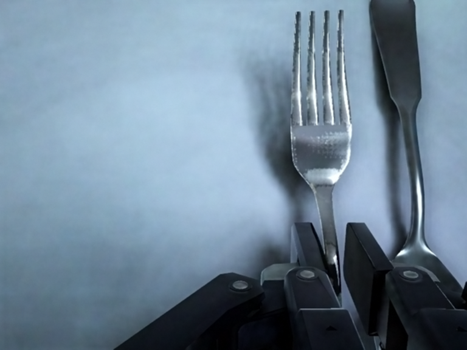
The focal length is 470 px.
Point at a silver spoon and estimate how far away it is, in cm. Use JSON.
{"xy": [400, 50], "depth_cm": 20.8}
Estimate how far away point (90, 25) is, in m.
0.218
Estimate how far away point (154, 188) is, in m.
0.197
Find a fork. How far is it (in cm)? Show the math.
Pixel: (331, 152)
Edge pixels: (292, 158), (349, 158)
Span in the image = 349 − 292 = 57 px
True span ≈ 2.2 cm
Depth = focal length × true span ÷ span in the image = 470 × 2.2 ÷ 57 = 18.1 cm
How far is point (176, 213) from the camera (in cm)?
19.4
